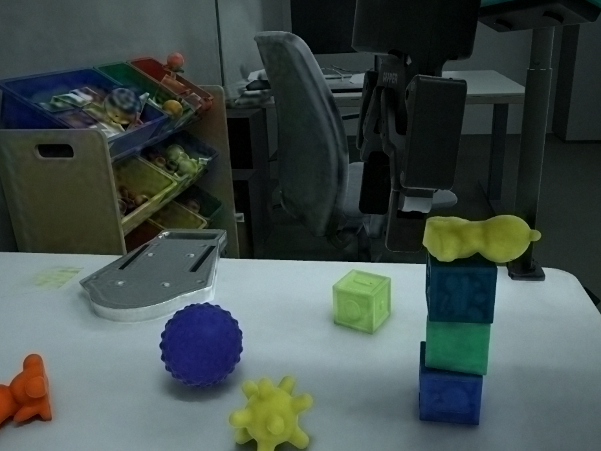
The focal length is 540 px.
the chair at (297,100) range from camera = 75.1 inches
more distant: the grey metal plate at (160,280) or the purple ball at (199,332) = the grey metal plate
more distant: the light green cube at (358,295) or the orange toy at (32,400) = the light green cube
the spot at (22,344) camera distance = 26.2 inches
deeper object, the spot at (35,158) vs the spot at (228,448) = the spot at (35,158)
depth to the spot at (576,442) = 18.5 inches
